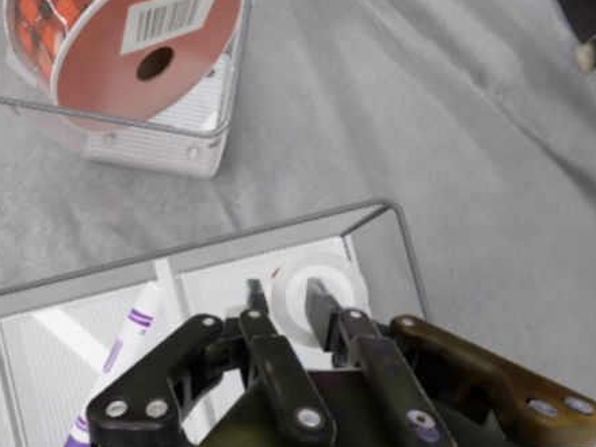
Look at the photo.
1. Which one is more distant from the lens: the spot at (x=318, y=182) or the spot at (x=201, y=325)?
spot at (x=318, y=182)
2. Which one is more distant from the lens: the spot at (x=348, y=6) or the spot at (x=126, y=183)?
spot at (x=348, y=6)
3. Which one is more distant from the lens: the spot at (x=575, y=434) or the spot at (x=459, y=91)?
spot at (x=459, y=91)
